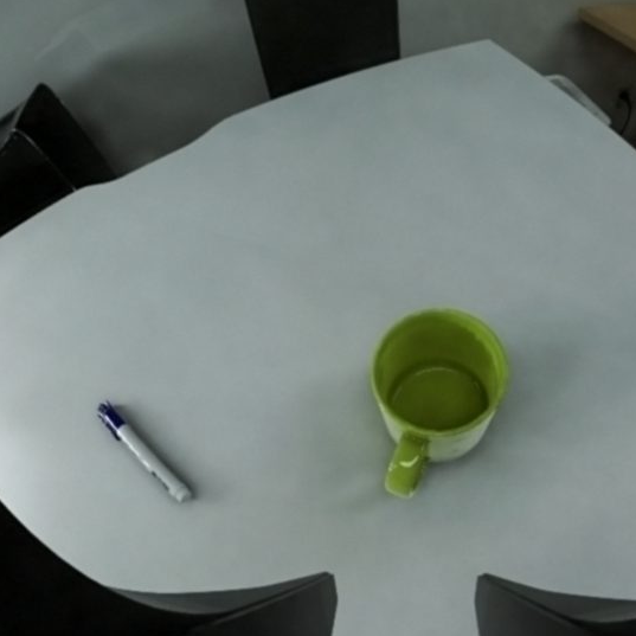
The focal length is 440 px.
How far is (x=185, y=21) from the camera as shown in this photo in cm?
71.1

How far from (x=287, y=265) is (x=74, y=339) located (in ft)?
0.877

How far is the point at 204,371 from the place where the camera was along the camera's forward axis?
40.8 cm

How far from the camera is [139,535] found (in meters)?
0.342

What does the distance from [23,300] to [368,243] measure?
471 millimetres

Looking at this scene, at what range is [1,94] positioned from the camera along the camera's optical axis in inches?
27.22

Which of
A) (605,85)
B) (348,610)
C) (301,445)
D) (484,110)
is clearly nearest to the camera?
(348,610)

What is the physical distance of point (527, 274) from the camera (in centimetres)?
38.4

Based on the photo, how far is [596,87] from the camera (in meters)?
1.034

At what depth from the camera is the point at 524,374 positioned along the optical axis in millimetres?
339

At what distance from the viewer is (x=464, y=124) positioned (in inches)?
19.92

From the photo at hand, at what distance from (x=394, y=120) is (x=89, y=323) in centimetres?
45.7

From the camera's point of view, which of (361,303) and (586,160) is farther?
(586,160)

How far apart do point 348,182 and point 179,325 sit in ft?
0.802

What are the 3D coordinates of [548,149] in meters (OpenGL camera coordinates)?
(0.278, 0.207, -0.458)

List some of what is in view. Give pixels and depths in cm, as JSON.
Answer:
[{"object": "white marker", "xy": [154, 467], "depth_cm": 35.5}, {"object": "green mug", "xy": [436, 406], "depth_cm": 33.8}]

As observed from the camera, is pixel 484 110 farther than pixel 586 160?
Yes

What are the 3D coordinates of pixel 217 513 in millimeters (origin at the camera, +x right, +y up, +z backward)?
(-89, -161, -340)
